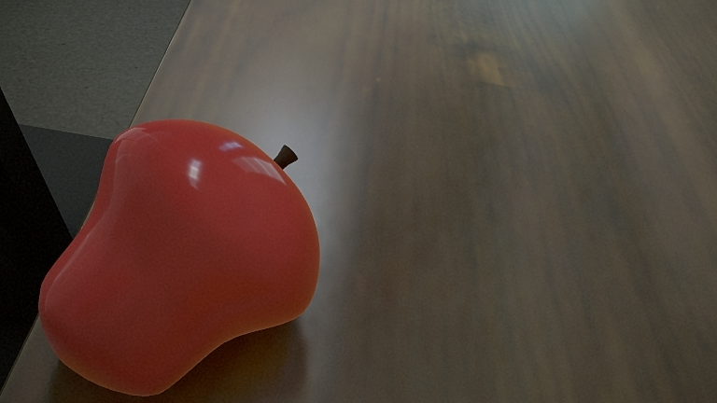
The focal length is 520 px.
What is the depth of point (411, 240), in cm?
16.7
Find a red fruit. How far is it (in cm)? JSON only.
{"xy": [202, 227], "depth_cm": 9.6}
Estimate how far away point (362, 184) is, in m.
0.178
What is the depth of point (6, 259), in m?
0.654
